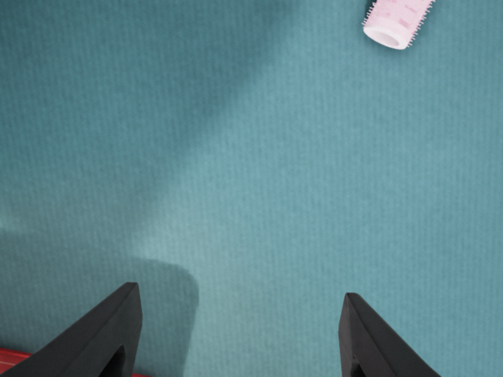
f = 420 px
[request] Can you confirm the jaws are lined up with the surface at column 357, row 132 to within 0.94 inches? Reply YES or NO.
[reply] NO
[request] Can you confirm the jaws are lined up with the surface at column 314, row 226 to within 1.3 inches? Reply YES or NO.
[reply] NO
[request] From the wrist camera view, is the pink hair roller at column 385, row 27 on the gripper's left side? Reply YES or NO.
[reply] NO
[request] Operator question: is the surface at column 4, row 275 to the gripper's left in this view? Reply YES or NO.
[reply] YES
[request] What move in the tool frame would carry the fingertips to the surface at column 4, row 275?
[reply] 4.9 inches to the left / 2.6 inches down / 3.2 inches forward
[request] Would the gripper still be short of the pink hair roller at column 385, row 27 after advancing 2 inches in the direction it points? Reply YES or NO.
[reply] YES
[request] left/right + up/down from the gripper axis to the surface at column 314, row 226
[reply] 1.3 inches to the right / 1.7 inches down
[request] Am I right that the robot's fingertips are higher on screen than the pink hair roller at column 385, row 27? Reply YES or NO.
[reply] NO
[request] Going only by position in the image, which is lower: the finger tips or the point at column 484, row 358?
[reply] the point at column 484, row 358
